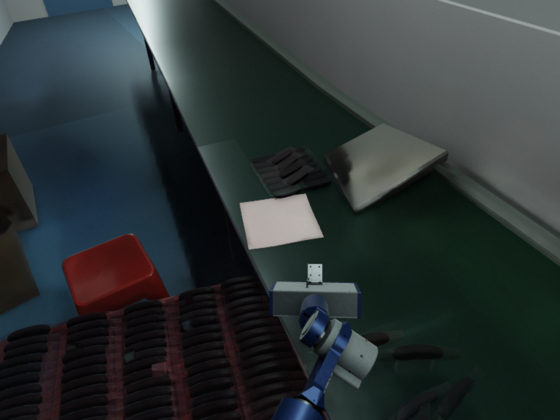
Query: How far off is point (366, 166) from whoever took this picture? In metres, please.
Result: 1.23 metres
Query: Any idea how far the black curved strip near (242, 287) is from the pale grey block near (364, 167)? In metres, please.
Result: 0.51 metres
Query: which one closer to camera, the pale grey block near (364, 167) or the black curved strip near (242, 287)?
Result: The black curved strip
Query: For the log: distance between point (392, 154) and point (509, 387)? In metres, please.
Result: 0.71 metres
Query: closer one? point (161, 225) / point (415, 245)
Result: Point (415, 245)
Query: How much farther from the camera is point (392, 154) than point (509, 387)? In metres, please.
Result: 0.53 metres
